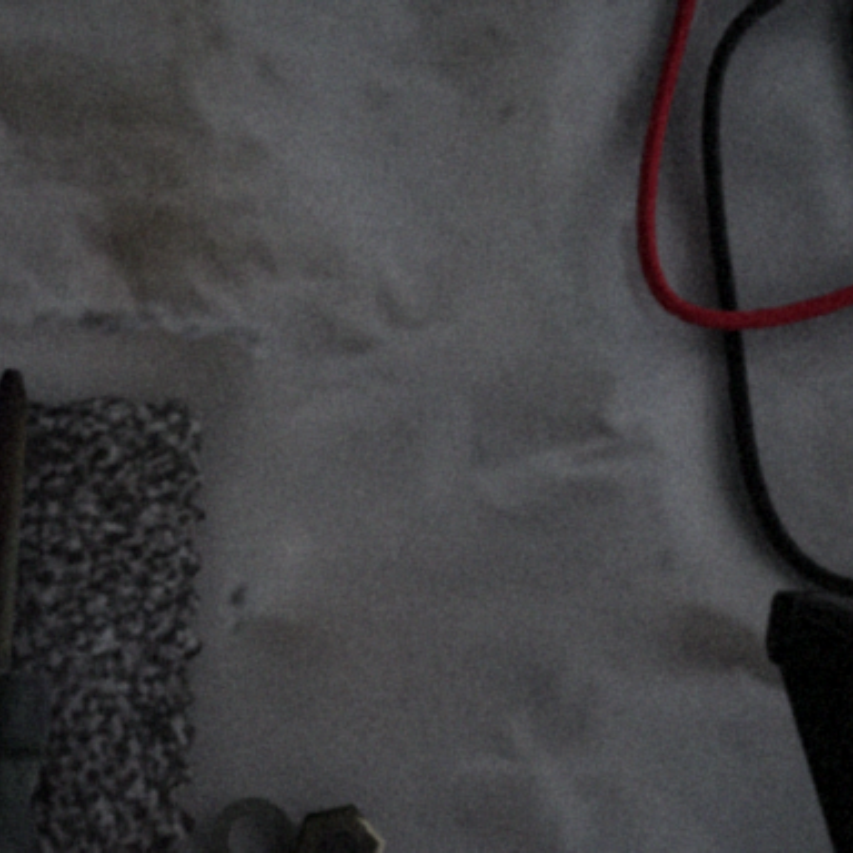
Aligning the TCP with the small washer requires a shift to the left.
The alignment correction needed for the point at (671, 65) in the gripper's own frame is 67 millimeters to the right and 11 millimeters up.
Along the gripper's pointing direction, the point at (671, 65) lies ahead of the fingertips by 172 millimeters.
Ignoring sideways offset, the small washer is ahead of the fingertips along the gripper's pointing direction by 84 millimeters.
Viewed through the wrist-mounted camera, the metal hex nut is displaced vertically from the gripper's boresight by 89 millimeters down.
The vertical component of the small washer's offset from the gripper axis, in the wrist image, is 89 millimeters down.
